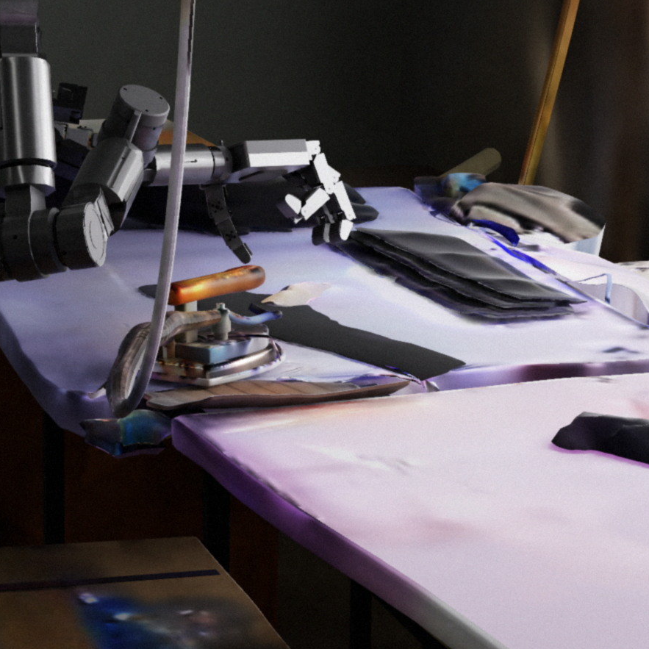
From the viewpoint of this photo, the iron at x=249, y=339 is 11.9 ft away.
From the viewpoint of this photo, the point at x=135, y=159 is 11.5 ft away.
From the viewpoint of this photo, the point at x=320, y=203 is 12.3 ft away.
